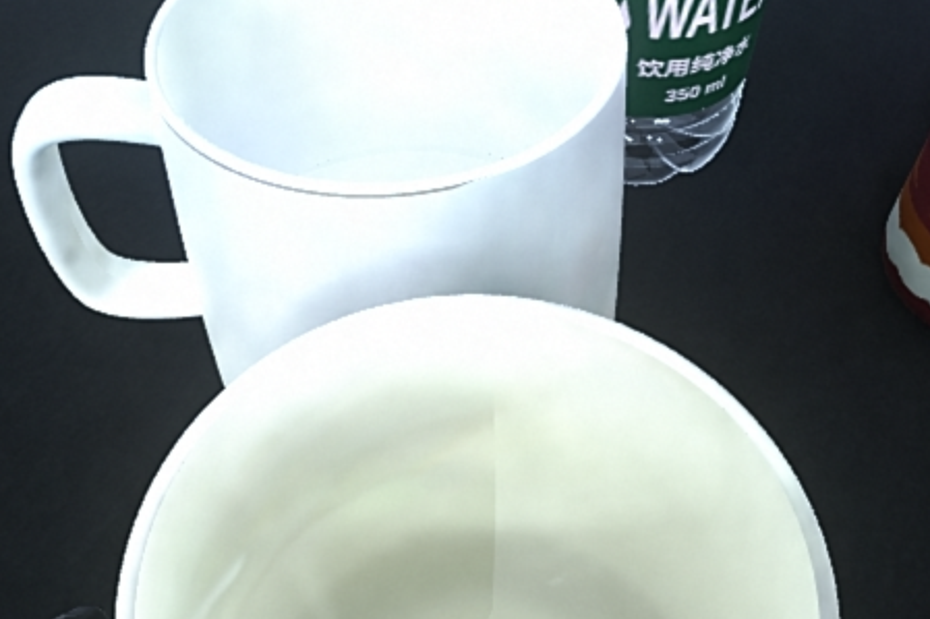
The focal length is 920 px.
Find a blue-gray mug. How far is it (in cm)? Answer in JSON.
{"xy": [496, 615], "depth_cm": 18.6}
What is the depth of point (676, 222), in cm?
25.8
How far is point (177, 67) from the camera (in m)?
0.171
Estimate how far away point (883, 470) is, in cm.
21.2
